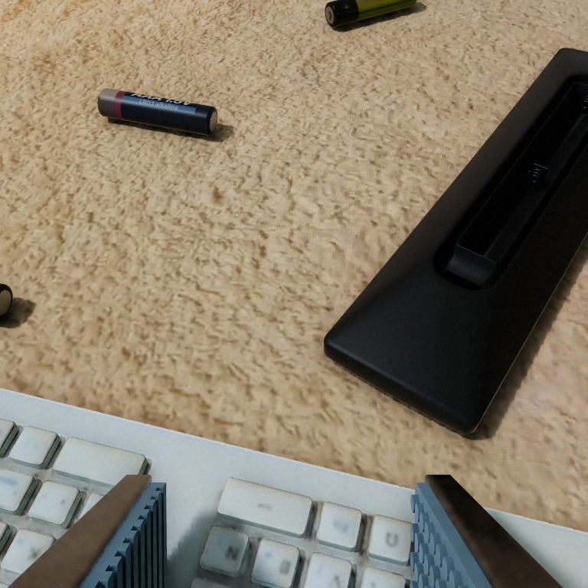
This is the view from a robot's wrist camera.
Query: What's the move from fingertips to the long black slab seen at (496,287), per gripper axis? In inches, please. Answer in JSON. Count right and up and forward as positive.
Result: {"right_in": 2.1, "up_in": 1.7, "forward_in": 2.1}
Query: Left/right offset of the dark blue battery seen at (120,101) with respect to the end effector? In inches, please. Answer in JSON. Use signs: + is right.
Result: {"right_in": -2.4}
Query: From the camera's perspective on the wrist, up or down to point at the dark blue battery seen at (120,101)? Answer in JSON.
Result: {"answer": "up"}
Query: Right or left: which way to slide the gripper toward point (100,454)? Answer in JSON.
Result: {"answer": "left"}
